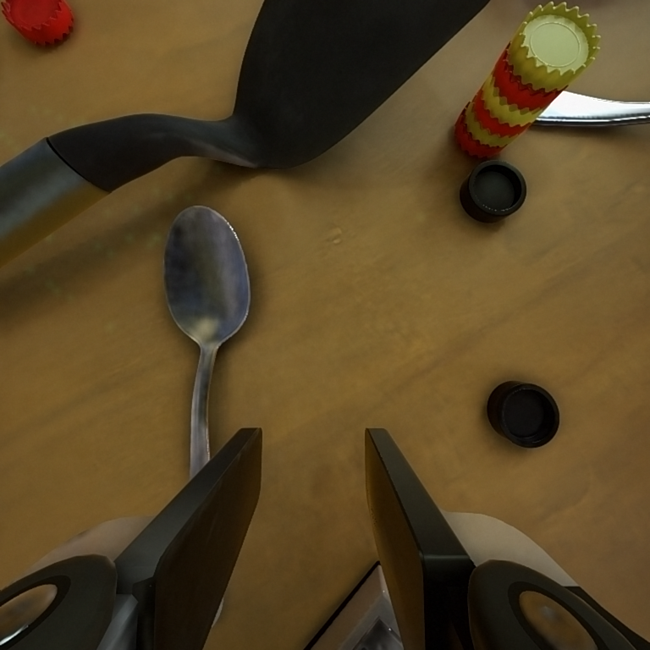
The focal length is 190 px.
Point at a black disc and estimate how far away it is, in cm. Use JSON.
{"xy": [496, 193], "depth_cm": 10.3}
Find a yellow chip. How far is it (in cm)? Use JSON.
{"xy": [518, 117], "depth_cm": 8.9}
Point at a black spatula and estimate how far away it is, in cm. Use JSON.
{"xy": [305, 90], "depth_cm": 9.1}
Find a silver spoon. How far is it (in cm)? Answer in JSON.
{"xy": [214, 297], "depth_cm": 9.8}
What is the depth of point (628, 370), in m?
0.102
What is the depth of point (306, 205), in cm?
10.6
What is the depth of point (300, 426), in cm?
9.7
